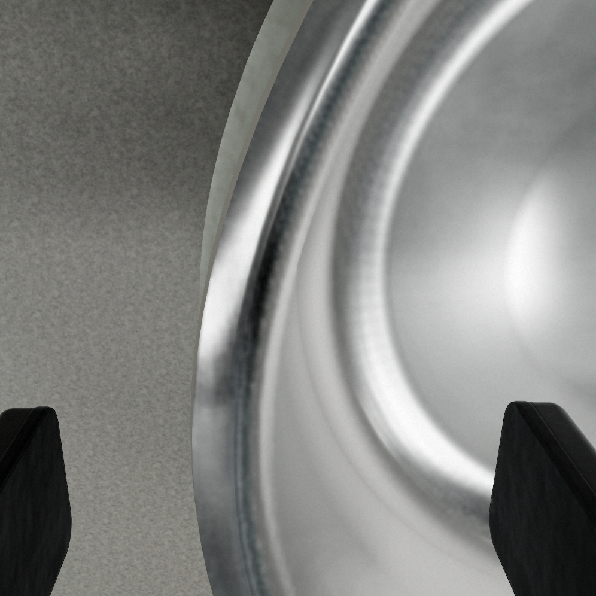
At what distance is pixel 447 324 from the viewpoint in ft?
0.638

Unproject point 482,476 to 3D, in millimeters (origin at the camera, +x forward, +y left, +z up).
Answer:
(211, -57, -55)

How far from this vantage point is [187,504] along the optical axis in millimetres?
260

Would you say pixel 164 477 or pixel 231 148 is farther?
pixel 164 477

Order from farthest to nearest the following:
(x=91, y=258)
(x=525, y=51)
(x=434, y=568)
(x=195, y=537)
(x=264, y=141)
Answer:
(x=195, y=537) → (x=91, y=258) → (x=434, y=568) → (x=525, y=51) → (x=264, y=141)

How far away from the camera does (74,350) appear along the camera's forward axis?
235 mm

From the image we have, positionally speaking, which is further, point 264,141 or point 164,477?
point 164,477

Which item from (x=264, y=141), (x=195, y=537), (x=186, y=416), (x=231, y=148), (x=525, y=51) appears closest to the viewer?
(x=264, y=141)

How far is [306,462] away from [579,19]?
0.122m

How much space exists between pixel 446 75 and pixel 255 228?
0.356 feet

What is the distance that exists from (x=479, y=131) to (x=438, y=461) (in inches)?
3.82

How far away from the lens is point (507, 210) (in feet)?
0.600

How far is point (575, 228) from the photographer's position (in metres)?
0.184

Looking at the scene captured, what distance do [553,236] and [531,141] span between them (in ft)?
0.085

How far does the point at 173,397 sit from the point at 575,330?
0.134 meters

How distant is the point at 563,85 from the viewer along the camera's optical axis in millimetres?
172

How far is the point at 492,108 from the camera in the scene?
0.173m

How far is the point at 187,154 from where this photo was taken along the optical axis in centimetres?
21.2

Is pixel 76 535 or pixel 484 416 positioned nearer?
pixel 484 416

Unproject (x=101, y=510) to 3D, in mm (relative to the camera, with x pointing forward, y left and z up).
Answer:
(261, 77, -83)

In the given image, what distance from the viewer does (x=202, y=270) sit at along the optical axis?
0.414 ft

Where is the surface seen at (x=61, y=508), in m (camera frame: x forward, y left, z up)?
(0.087, 0.031, -0.028)

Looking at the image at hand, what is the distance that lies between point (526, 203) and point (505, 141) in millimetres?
17
